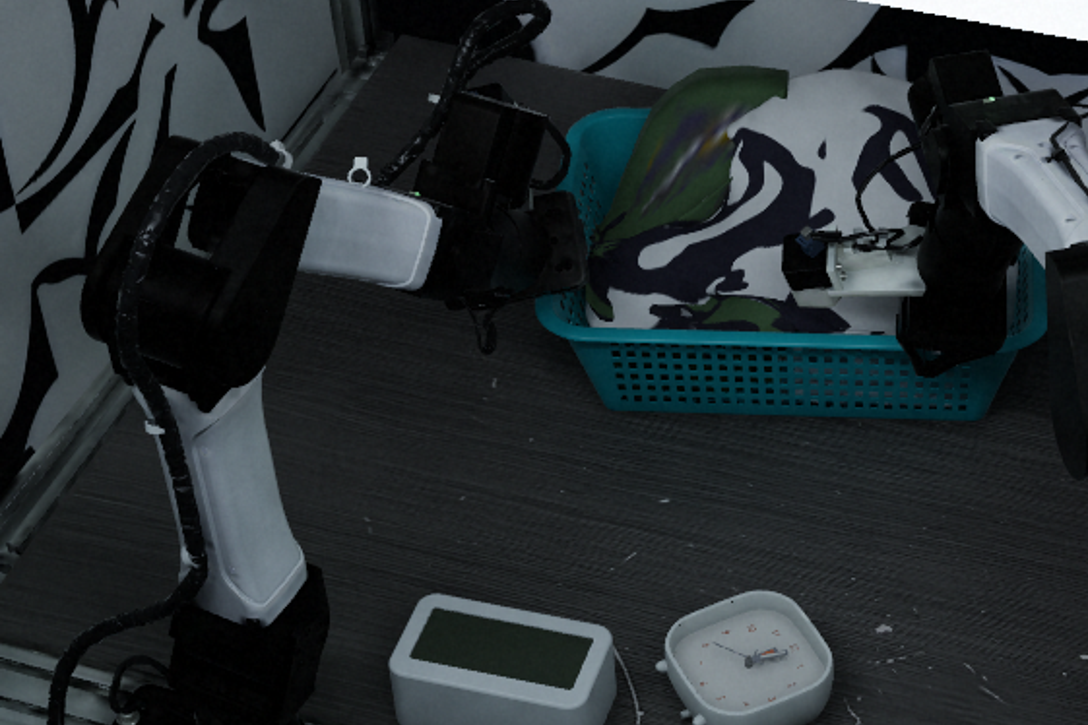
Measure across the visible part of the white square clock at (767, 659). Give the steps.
True span ≈ 10.0 cm
Opposite edges: (680, 698), (822, 636)
Apparent span = √((822 − 680)² + (698 − 636)²) = 155 px
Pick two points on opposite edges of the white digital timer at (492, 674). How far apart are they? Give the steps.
True span ≈ 14.4 cm
Opposite edges: (392, 655), (613, 699)
Apparent span = √((613 − 392)² + (699 − 655)²) = 225 px
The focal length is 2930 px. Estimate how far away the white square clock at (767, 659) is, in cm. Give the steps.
Depth = focal length × true span ÷ apparent span = 2930 × 10.0 ÷ 155 = 189.0 cm
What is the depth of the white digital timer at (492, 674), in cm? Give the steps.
Depth = focal length × true span ÷ apparent span = 2930 × 14.4 ÷ 225 = 187.5 cm
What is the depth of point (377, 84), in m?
2.42
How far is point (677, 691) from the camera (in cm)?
188.4
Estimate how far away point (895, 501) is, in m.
2.04
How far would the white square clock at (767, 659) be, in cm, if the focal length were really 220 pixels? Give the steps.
Depth = focal length × true span ÷ apparent span = 220 × 10.0 ÷ 155 = 14.2 cm
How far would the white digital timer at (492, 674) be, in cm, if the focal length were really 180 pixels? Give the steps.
Depth = focal length × true span ÷ apparent span = 180 × 14.4 ÷ 225 = 11.5 cm
